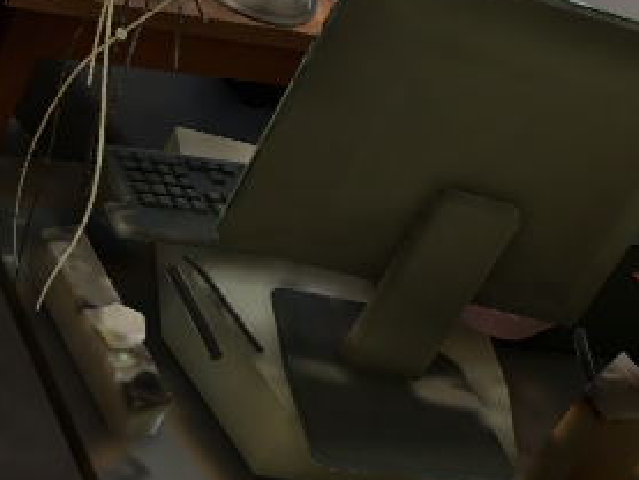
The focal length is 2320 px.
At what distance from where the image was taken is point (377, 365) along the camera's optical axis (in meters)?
2.304

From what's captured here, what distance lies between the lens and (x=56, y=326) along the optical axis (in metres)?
2.301

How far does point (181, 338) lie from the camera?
2336 mm

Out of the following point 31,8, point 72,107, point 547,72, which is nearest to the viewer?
point 547,72

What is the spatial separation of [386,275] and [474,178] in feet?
0.438

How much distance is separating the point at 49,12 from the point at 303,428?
540 millimetres

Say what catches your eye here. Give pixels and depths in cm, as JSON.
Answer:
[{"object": "power strip", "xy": [134, 400], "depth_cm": 218.5}, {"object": "dark grey monitor", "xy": [418, 75], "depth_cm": 211.3}]

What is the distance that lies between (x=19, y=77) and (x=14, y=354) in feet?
2.422

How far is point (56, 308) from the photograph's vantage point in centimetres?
230.0

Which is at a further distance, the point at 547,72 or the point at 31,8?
the point at 31,8

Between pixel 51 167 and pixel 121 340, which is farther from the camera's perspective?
pixel 51 167

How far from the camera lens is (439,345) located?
2303 millimetres

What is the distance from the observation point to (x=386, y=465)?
219.2 centimetres

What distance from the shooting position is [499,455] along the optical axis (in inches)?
89.97

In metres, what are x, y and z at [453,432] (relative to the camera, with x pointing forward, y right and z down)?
(2.283, 0.132, 0.190)

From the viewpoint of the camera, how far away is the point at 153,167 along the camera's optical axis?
239.0 centimetres

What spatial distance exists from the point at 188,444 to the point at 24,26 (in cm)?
48.7

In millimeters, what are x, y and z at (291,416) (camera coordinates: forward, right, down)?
(2215, -26, 169)
